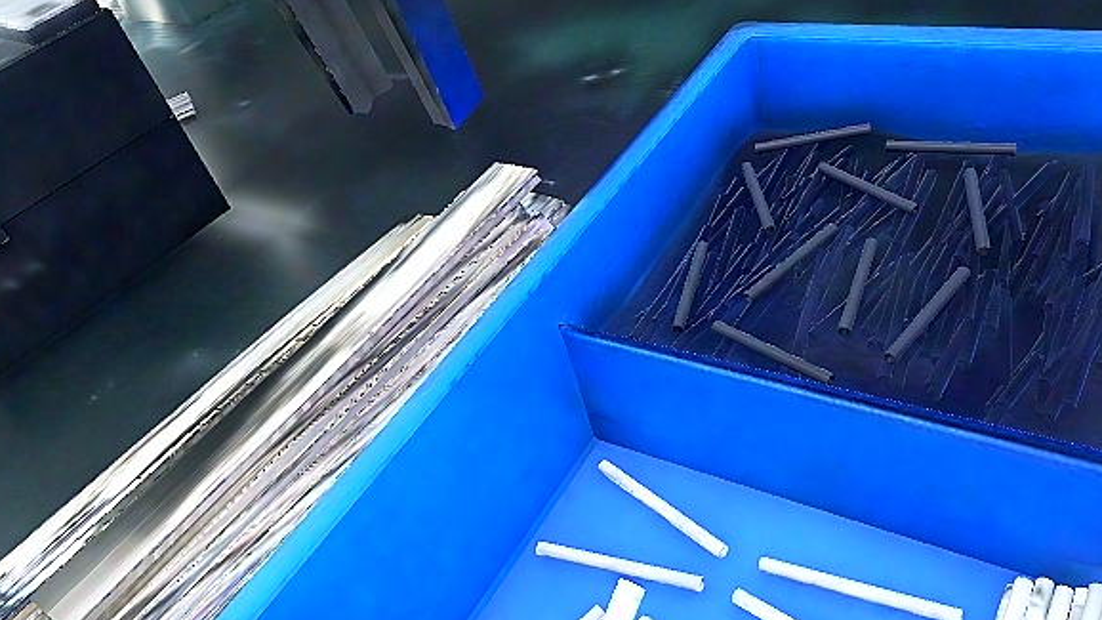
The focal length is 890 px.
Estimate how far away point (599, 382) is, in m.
0.329
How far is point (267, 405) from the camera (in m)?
0.342
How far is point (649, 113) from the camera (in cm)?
55.2
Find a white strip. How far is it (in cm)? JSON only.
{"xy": [121, 561], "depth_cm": 30.2}
